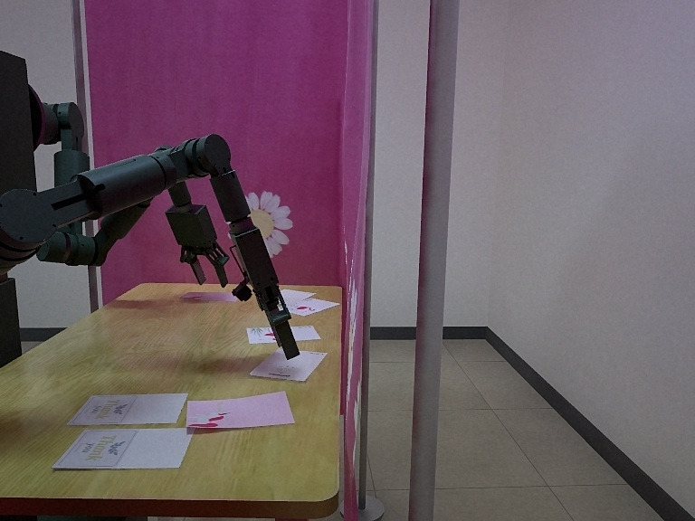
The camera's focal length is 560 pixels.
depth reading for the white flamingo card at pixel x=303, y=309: 130.8 cm
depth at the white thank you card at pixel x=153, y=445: 68.0 cm
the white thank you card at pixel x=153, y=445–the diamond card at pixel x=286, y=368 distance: 29.3 cm
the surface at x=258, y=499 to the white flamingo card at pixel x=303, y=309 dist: 74.2 cm
